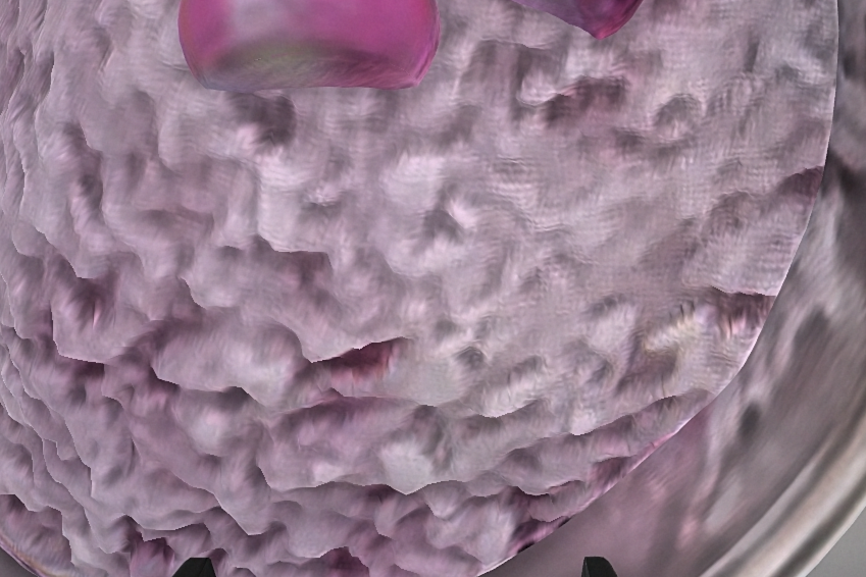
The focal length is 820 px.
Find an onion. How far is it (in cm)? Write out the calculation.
Pixel: (269, 31)
Edge pixels: (178, 15), (439, 15)
Apparent size = 439 − 178 = 261 px
True size ≈ 4.9 cm
Depth = focal length × true size ÷ apparent size = 820 × 4.9 ÷ 261 = 15.4 cm
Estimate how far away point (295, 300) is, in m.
0.165
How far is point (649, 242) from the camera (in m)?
0.187
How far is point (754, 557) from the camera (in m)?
0.164
